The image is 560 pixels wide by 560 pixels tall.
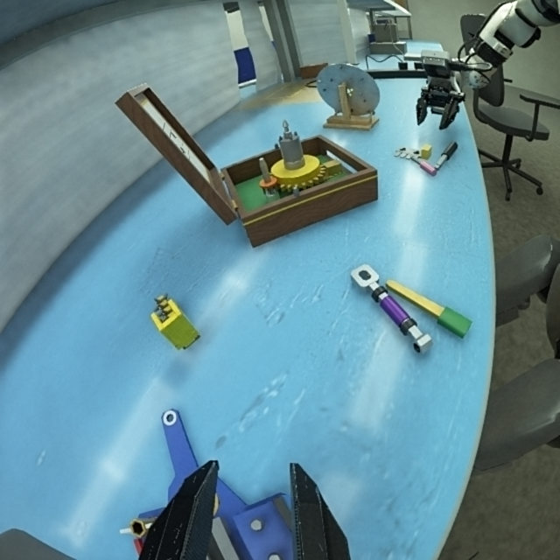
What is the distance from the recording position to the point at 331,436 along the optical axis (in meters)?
0.170

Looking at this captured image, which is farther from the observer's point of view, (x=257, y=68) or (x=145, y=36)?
(x=257, y=68)

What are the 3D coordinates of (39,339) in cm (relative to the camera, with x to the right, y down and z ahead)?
(-35.4, 8.7, 30.5)

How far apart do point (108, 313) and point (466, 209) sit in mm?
450

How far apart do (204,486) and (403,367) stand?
0.527ft

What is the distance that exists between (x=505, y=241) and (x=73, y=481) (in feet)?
5.729

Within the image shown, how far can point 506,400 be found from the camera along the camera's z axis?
0.231m

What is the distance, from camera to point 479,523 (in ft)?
1.585

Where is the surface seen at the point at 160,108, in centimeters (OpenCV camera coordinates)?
(-15.0, -21.6, 28.9)

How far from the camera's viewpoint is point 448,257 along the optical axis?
0.243 meters

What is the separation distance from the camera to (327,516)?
0.229 feet

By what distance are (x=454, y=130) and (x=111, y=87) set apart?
0.744m

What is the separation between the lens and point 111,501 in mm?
154

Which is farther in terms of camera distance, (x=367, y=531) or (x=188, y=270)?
(x=188, y=270)

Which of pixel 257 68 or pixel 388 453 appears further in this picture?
pixel 257 68

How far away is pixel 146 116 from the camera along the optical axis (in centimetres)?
18.2

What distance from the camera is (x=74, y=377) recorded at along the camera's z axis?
247mm
